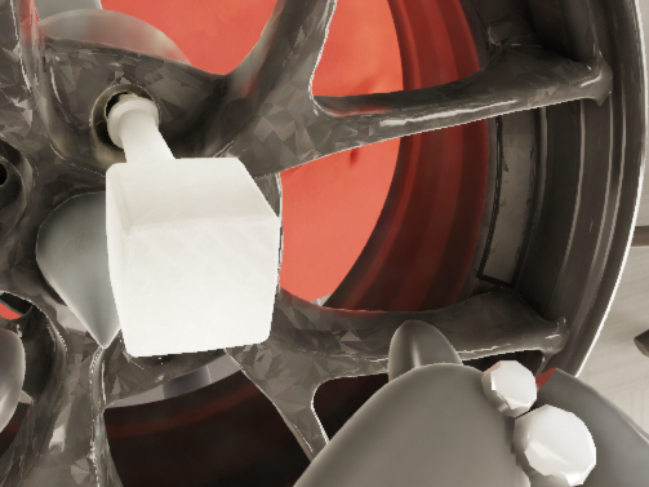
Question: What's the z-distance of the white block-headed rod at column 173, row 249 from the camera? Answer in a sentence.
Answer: That's 0.175 metres.

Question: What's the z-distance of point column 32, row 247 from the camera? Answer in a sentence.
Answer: That's 0.278 metres.

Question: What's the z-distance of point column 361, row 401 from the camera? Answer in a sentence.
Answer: That's 0.413 metres.

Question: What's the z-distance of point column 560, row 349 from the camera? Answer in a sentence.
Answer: That's 0.344 metres.

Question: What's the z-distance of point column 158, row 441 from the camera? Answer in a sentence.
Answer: That's 0.469 metres.

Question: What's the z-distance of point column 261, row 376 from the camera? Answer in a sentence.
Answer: That's 0.300 metres.

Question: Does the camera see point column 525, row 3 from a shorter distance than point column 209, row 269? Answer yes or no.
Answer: No

